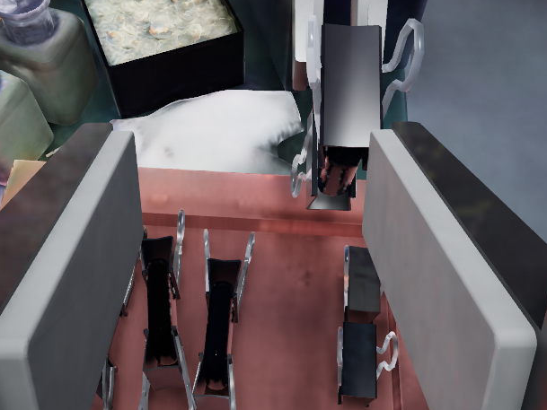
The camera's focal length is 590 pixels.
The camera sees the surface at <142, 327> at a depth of 10.9 inches.
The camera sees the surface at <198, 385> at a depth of 9.4 inches.
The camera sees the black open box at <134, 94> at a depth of 16.8 inches.
